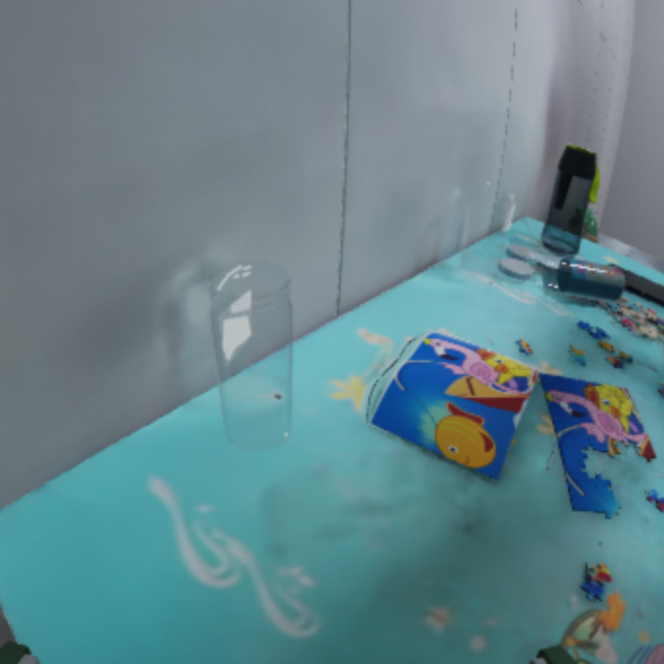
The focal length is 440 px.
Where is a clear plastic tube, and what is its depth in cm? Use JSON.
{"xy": [251, 380], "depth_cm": 24.9}
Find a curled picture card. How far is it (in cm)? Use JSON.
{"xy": [457, 420], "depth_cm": 29.4}
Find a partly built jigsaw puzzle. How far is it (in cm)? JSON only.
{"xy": [598, 418], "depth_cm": 30.7}
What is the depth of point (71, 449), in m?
0.273
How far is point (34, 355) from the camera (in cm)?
22.6
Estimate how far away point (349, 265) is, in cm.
41.0
